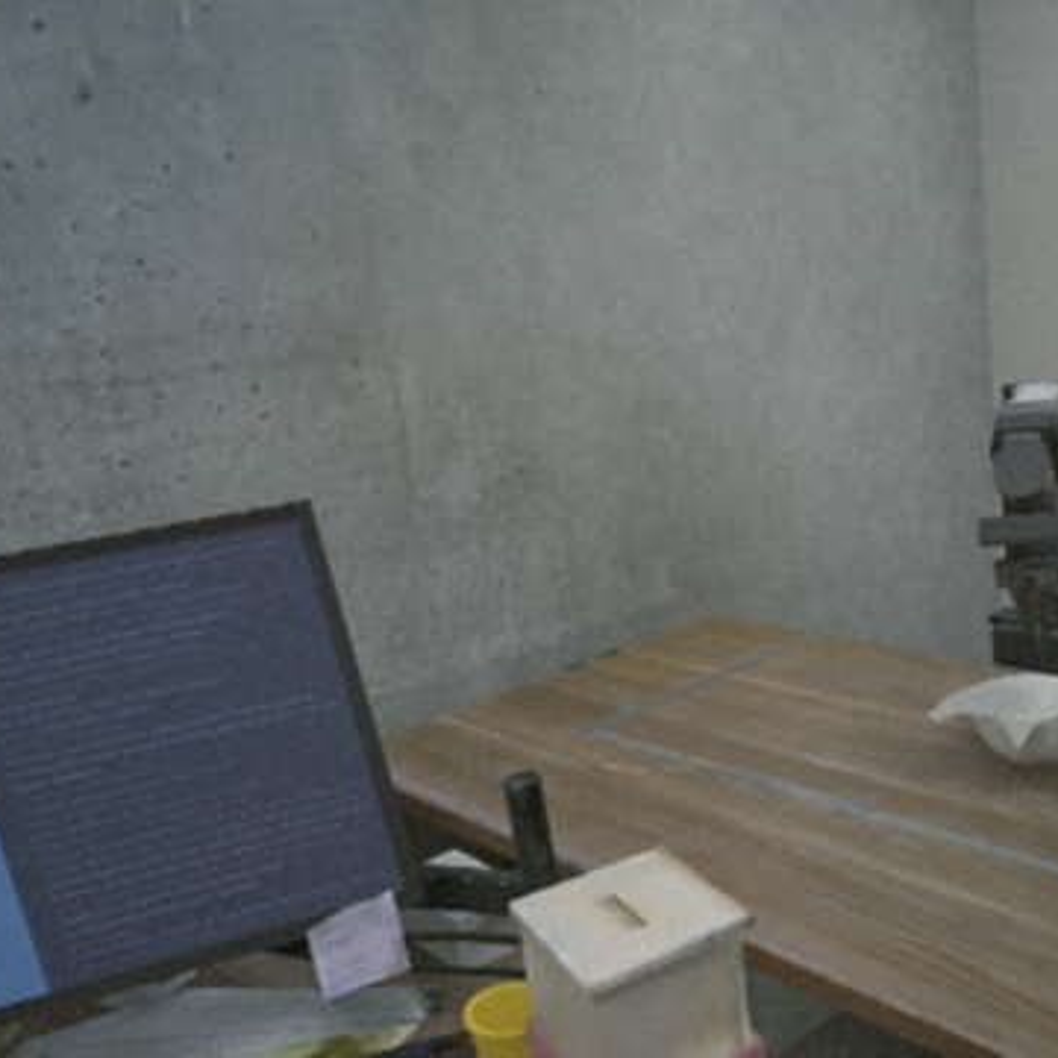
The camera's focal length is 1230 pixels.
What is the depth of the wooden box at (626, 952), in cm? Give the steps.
Real size ~ 17.7 cm
Edge pixels: (523, 952), (743, 952)
Size in the image = 743 - 523 = 220 px
Depth = focal length * real size / size in the image = 1230 * 17.7 / 220 = 99.0 cm
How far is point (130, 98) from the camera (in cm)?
138.2
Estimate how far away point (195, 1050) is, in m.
1.14
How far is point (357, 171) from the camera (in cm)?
157.6
